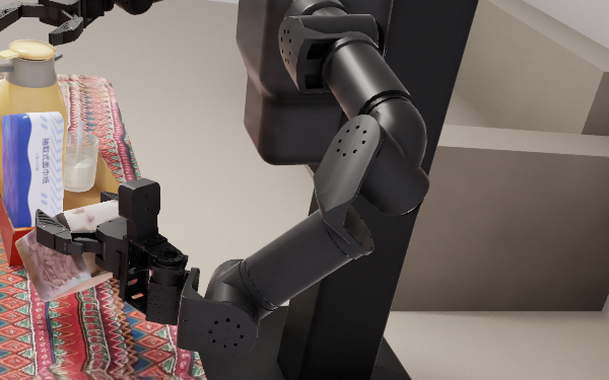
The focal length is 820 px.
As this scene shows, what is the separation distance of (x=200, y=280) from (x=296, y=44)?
1.686 meters

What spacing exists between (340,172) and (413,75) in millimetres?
598

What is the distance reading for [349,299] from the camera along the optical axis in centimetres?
171.4

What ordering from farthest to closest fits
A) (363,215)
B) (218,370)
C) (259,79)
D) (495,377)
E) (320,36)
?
(495,377)
(218,370)
(363,215)
(259,79)
(320,36)

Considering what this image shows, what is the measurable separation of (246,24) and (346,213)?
1.945ft

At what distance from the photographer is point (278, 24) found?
4.341 feet

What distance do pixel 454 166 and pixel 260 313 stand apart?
164.5cm

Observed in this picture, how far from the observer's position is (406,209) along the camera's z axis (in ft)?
3.340

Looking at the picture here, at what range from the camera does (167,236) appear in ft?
9.712

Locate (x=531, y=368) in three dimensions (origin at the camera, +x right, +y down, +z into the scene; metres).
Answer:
(0.727, 0.573, 2.652)

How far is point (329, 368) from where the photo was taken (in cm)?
179.1

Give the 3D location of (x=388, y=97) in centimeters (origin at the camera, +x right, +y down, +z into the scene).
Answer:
(10.6, -11.7, 105.0)

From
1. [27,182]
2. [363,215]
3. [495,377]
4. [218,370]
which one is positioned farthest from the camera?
[495,377]

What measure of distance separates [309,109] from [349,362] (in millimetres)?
632

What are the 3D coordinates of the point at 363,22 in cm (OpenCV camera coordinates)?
(8.7, -24.7, 122.1)

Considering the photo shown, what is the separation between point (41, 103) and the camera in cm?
142.2

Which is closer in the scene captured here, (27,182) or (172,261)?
(172,261)

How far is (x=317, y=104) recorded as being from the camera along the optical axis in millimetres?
1449

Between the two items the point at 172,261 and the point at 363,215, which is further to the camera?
the point at 363,215

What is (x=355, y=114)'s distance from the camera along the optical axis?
1069mm

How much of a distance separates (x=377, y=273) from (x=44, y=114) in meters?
0.752

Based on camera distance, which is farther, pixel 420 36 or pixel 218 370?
pixel 218 370

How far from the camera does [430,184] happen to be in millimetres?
2589
